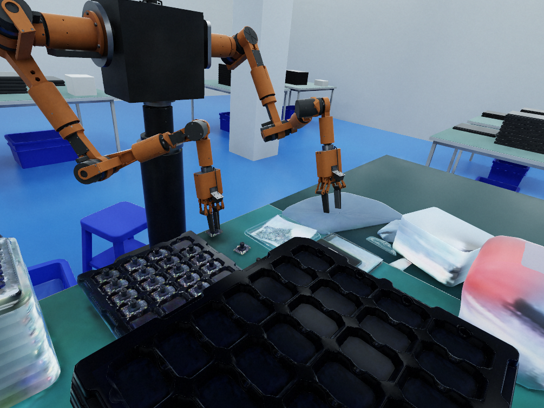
> Estimate the distance that separates the surface at (543, 213) and the surface at (142, 211). (Unit: m) No need to be exact.
Approximately 2.1 metres.
> distance from camera to the surface at (395, 367) in m? No need to be exact.
0.4 metres.
> At what distance from the camera does the surface at (420, 347) appear in m? No need to be exact.
Roughly 0.4 metres.
> Taking 0.9 metres as the threshold, is the surface at (543, 213) beyond it from the camera?
Yes
> Could you estimate how far the surface at (199, 81) is from the camera in m? No need to be exact.
Looks like 1.1 metres.
> Of the two, the surface at (142, 211) and the surface at (18, 235), which is closest to the camera?
The surface at (142, 211), by the look of it.
> Please report the distance between the lens and the surface at (69, 255). (Unit: m) No need to be exact.
The camera is 2.1 metres from the surface at (69, 255).
